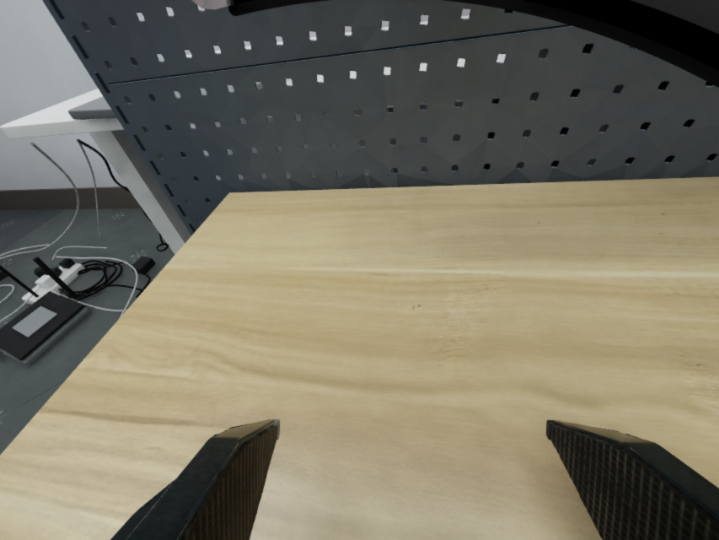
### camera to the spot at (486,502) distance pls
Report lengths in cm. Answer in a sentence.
From where the picture was taken, the spot at (486,502) is about 11 centimeters away.

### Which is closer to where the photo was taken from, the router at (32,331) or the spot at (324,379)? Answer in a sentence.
For the router at (32,331) versus the spot at (324,379), closer to the camera is the spot at (324,379).

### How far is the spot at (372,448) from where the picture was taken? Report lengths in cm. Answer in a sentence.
The spot at (372,448) lies at roughly 13 centimeters from the camera.

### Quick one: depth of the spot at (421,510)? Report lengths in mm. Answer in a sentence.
The distance from the camera to the spot at (421,510) is 113 millimeters.

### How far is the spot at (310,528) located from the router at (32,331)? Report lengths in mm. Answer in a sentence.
Measured point to point, the spot at (310,528) and the router at (32,331) are 1459 millimeters apart.

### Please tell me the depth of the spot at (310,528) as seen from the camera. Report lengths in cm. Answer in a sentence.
Along the camera's viewing axis, the spot at (310,528) is 11 centimeters out.

